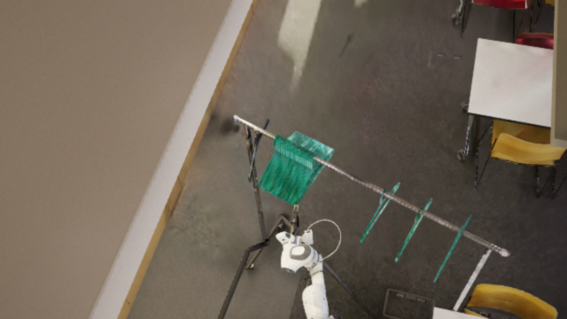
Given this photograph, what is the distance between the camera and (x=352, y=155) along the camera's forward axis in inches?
194.57

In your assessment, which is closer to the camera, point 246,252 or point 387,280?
point 246,252

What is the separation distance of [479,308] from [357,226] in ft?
3.450

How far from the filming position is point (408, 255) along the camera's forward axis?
4425mm

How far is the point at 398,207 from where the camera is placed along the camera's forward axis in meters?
4.651

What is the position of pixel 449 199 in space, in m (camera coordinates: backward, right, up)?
(-4.668, 1.308, -0.317)

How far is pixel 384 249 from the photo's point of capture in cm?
446.2

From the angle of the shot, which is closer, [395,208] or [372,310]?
[372,310]

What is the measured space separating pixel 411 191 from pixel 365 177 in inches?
15.05

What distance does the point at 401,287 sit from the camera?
14.080 ft

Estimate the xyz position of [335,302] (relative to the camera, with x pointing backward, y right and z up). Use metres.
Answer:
(-4.253, 0.372, -1.026)

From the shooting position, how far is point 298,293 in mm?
4303

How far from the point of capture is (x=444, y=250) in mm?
4435

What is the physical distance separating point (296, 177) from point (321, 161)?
25.7cm

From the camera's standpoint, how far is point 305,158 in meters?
3.041

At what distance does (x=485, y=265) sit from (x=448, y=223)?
1.782 meters

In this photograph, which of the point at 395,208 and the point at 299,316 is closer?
the point at 299,316
